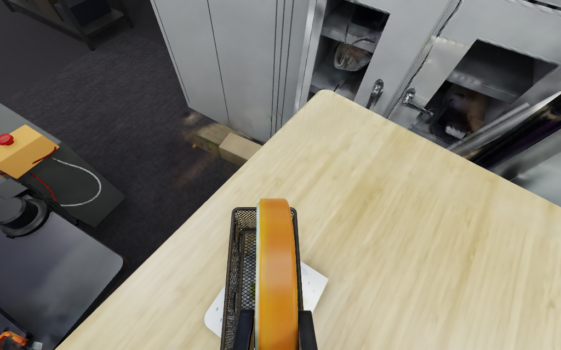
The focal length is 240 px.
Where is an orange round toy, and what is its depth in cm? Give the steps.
Location: (284, 314)
Edge pixels: (255, 273), (296, 273)
Apparent size = 296 − 255 = 41 px
Real size ≈ 2.0 cm
Depth = focal length × real size ÷ apparent size = 240 × 2.0 ÷ 41 = 11.7 cm
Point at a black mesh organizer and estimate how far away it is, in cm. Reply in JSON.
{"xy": [239, 239], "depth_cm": 24.4}
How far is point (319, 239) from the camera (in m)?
0.288
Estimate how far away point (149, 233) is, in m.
1.213
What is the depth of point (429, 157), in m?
0.359
